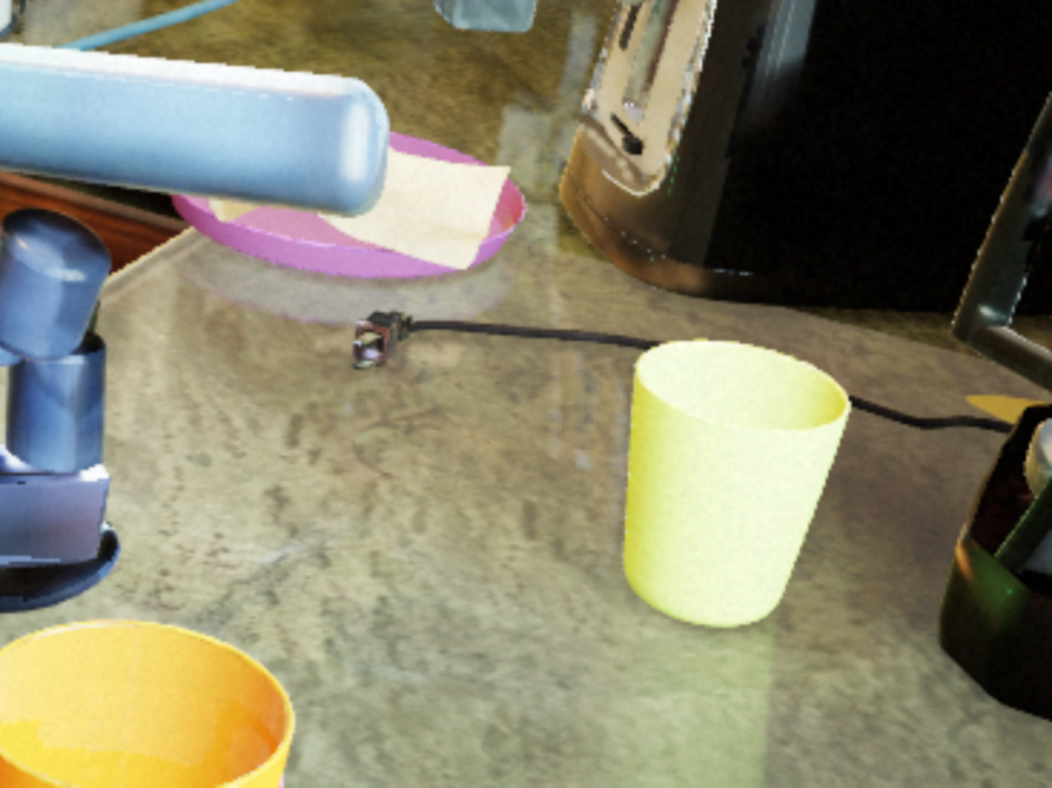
1. 1 inch of clearance, enough for the yellow-green cup near [706, 528]?
No.
2. what is distance of the yellow-green cup near [706, 528] to the camera
Roughly is fine.
About 31 inches.
3. Report the depth value at the blue cable near [130, 27]. Roughly is fine.
About 53 inches.
4. Actual length of the yellow-green cup near [706, 528], please. Roughly is fine.
About 4 inches.
